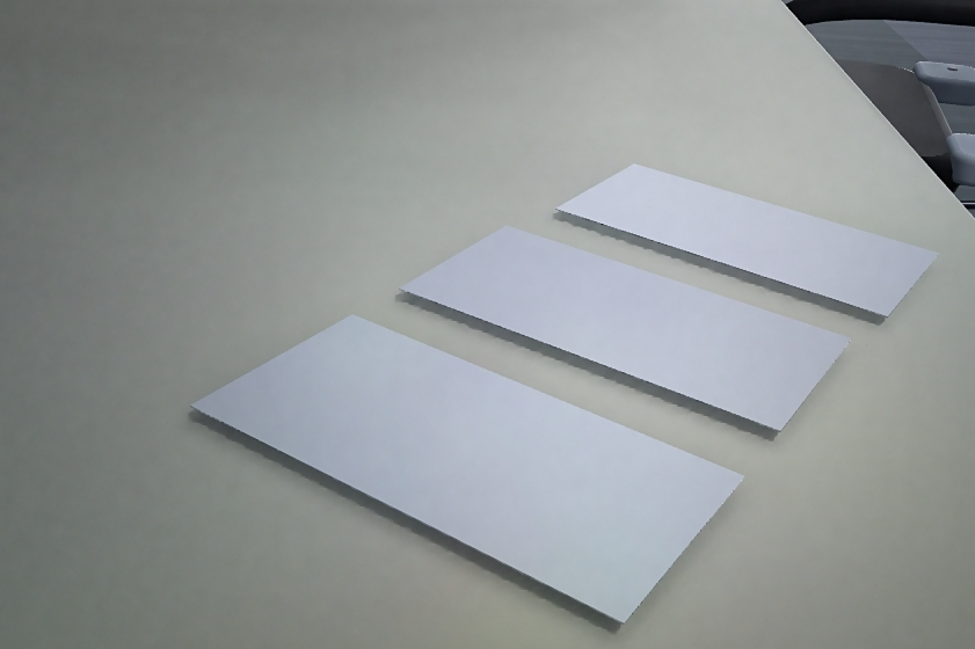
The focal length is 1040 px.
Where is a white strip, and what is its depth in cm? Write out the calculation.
Pixel: (675, 218)
Edges: (589, 190), (913, 285)
Span in pixels = √((913 - 589)² + (285 - 190)²) = 338 px
Real span ≈ 7.5 cm
Depth = focal length · real span / span in pixels = 1040 · 7.5 / 338 = 23.1 cm
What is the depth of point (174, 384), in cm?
16.5
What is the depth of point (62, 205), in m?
0.22
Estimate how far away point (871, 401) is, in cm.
17.5
